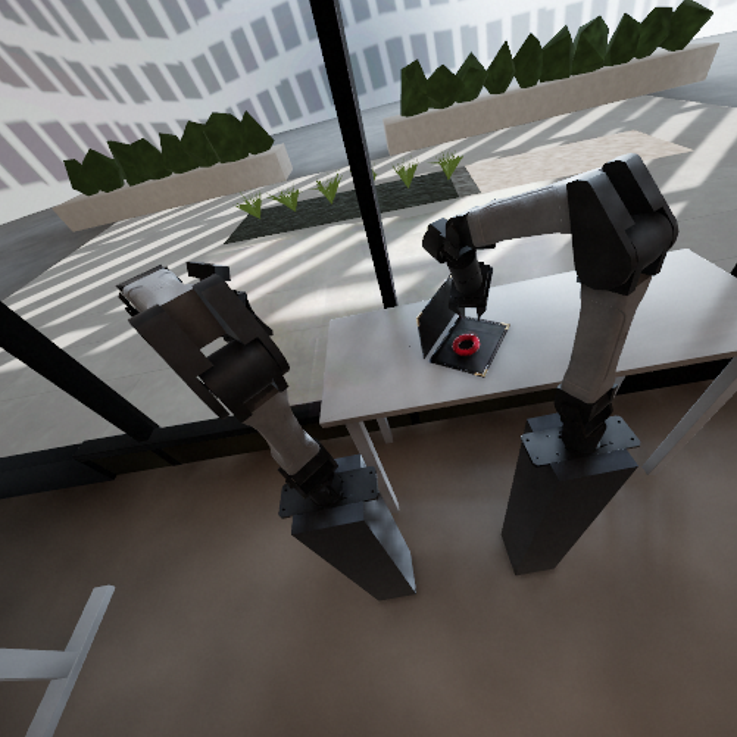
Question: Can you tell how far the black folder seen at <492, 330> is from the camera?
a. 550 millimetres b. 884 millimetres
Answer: b

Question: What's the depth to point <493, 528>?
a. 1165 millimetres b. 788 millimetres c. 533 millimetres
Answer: a

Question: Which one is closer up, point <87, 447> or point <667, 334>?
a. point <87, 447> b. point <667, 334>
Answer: b

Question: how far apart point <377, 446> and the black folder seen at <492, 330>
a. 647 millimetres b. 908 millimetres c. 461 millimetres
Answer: b

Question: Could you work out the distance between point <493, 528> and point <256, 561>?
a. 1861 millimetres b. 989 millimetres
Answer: b

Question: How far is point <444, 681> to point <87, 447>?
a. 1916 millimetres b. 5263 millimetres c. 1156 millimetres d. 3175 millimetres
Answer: a

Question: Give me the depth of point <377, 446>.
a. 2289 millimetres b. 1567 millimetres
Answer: b

